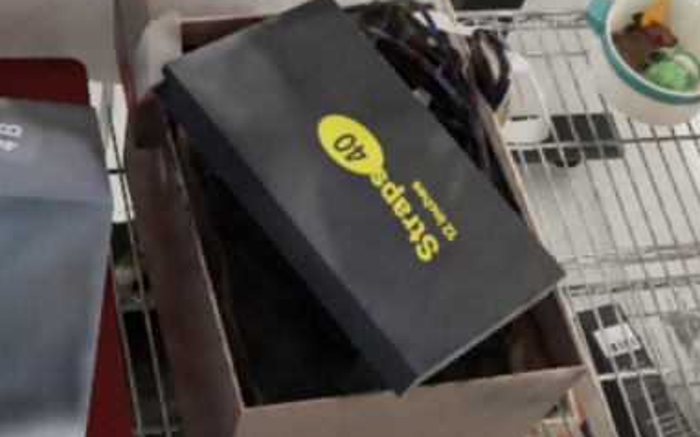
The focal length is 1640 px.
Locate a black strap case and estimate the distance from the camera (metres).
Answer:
[427, 210], 1.089 metres

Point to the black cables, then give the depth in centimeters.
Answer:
(467,114), 120.2 centimeters

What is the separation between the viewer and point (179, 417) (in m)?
1.43

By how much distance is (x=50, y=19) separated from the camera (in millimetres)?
1235

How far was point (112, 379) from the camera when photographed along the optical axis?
108.2cm

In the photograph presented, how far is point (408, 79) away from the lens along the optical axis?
49.76 inches

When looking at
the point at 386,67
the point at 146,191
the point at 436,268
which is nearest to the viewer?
the point at 436,268

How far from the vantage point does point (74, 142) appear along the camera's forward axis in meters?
1.04

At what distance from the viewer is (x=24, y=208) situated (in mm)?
919

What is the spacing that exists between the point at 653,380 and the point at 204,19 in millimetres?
938

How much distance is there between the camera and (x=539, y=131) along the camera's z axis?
130.0cm

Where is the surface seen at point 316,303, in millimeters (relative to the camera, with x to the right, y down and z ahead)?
(-22, 58, 1114)

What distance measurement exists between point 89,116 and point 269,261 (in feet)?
0.52

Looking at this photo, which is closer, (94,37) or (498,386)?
(498,386)

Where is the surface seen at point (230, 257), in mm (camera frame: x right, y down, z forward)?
(-82, 27, 1131)

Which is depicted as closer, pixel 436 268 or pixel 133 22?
pixel 436 268

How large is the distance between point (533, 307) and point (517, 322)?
0.02 m

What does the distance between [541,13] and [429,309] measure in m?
0.59

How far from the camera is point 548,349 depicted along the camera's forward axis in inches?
45.57
